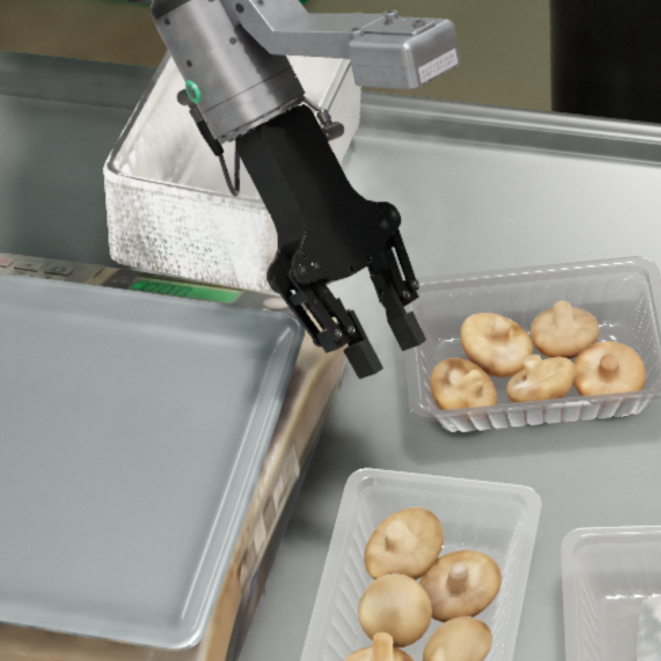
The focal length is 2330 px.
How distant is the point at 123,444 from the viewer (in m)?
1.350

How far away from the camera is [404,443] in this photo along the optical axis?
57.81 inches

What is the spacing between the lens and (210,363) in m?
1.387

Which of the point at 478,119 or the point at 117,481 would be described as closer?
the point at 117,481

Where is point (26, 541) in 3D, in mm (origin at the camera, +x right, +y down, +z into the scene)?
(-171, 118, 1311)

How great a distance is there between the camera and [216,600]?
1.260 metres

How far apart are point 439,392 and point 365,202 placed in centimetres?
18.3

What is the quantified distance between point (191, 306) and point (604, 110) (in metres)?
0.473

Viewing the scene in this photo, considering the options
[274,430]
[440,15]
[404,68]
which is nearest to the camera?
[404,68]

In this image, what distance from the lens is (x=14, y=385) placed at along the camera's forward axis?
1.388 meters

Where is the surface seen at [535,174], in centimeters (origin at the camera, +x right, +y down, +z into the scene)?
(14.2, -10.9, 161.6)

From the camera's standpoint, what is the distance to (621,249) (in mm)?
1562

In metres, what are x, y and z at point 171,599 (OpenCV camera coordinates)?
(-0.087, 0.147, 1.276)

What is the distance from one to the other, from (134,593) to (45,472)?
0.105 meters

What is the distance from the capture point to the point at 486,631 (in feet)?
4.382

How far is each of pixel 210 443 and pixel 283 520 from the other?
0.085m

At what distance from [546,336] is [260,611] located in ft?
0.853

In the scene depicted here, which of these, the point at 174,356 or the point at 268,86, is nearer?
the point at 268,86

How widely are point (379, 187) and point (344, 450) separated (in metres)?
0.232

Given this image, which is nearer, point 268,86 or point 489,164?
point 268,86

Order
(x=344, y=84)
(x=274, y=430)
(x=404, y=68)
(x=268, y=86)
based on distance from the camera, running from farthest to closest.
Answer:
(x=344, y=84) > (x=274, y=430) > (x=268, y=86) > (x=404, y=68)

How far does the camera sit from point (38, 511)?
1.323 metres

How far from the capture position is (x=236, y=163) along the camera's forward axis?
1.384 m
